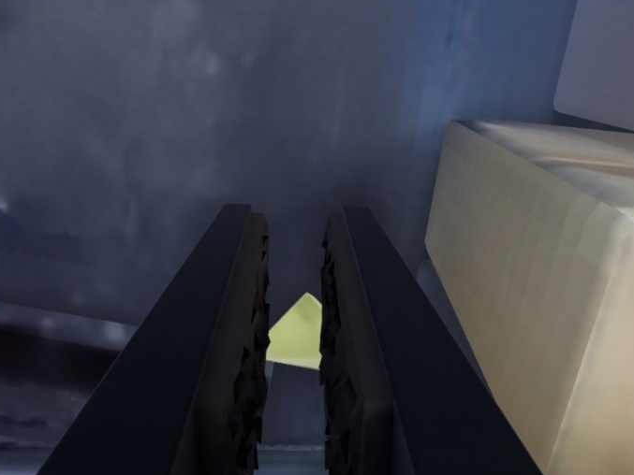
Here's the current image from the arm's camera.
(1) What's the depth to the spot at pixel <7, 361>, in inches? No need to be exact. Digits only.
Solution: 4
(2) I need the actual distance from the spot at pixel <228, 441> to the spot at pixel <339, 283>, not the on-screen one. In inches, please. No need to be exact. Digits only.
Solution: 1
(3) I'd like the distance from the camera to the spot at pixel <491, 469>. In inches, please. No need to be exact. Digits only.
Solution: 1
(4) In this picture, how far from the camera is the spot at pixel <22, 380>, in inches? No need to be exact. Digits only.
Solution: 4
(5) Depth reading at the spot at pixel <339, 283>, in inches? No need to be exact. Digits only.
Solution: 2
